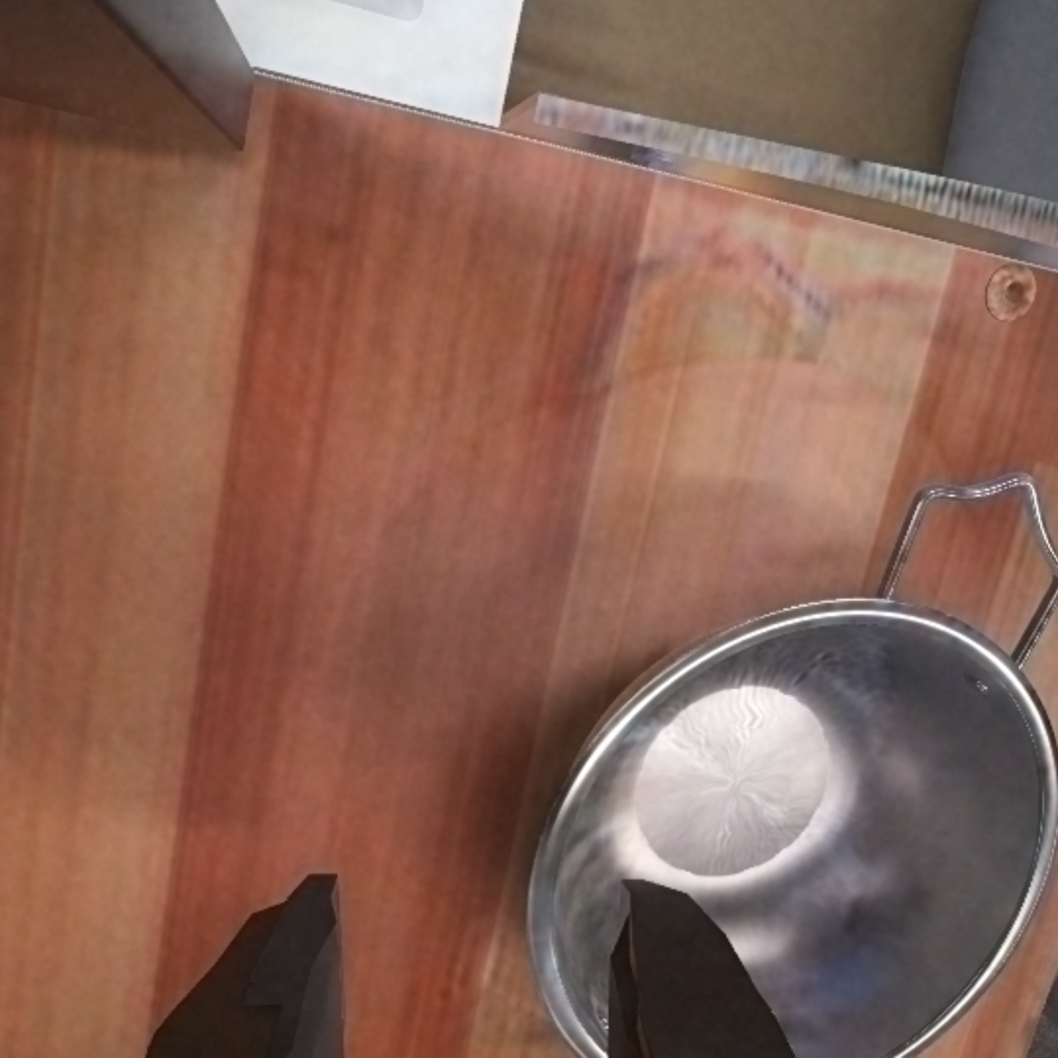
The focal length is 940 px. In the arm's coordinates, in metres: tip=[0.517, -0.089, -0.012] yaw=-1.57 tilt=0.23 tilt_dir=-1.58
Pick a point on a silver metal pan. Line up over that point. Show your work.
Silver metal pan: pixel (717, 764)
Spot straight below the gripper: (446, 804)
Gap right in the image ≈ 0.052 m
Gap up in the image ≈ 0.001 m
Image right, in the arm's axes = (cos(yaw), sin(yaw)) = (cos(-1.57), sin(-1.57)) = (0.001, -1.000)
Image up, in the arm's axes = (-sin(yaw), cos(yaw)) = (1.000, 0.001)
Move = gap right * image right + gap up * image up = 0.052 * (0.001, -1.000) + 0.001 * (1.000, 0.001) = (0.001, -0.052) m
Target = tip + move = (0.517, -0.089) + (0.001, -0.052) = (0.518, -0.141) m
Distance to move = sqrt(0.001^2 + (-0.052)^2) = 0.052 m
Lined up to begin with (within 0.02 m)? 0.052 >= 0.02, so no
